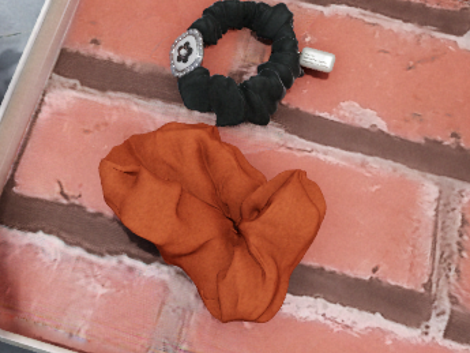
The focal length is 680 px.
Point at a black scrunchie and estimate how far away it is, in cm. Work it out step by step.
Pixel: (228, 108)
Edges: (195, 110), (294, 14)
Apparent size = √((294 − 195)² + (110 − 14)²) = 138 px
Physical size ≈ 6.9 cm
Depth = focal length × physical size / apparent size = 680 × 6.9 / 138 = 34.0 cm
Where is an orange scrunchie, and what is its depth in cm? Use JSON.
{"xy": [157, 180], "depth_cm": 25.6}
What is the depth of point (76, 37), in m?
0.344
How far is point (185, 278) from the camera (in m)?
0.300
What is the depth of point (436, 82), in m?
0.350
